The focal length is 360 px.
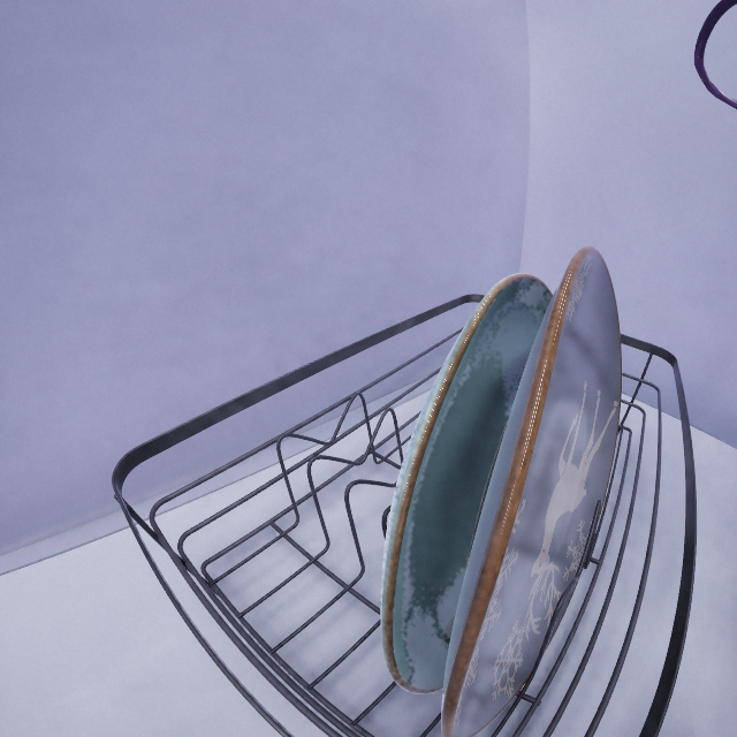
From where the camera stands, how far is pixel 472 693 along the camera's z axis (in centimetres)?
8.8

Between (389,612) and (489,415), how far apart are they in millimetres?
92

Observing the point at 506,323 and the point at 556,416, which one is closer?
the point at 556,416

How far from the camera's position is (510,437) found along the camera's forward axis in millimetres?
65

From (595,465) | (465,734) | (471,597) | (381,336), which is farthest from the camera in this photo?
(381,336)

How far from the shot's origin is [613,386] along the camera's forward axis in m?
0.188

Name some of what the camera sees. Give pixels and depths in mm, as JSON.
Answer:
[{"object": "grey round plate", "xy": [585, 350], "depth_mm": 149}, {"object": "black wire dish rack", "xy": [266, 388], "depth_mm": 222}]

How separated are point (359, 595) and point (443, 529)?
10.1 centimetres

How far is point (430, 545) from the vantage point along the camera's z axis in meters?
0.118

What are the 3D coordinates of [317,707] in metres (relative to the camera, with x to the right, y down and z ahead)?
(-0.022, 0.145, 0.104)

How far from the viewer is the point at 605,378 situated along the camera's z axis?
181 millimetres

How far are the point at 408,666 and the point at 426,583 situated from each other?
1.34 inches

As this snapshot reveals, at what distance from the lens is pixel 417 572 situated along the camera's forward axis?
113mm

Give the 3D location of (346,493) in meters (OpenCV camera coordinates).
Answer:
(-0.012, 0.065, 0.179)

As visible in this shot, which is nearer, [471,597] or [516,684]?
[471,597]

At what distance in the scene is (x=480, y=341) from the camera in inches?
5.06

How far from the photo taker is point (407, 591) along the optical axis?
107 mm

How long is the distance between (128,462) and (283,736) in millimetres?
150
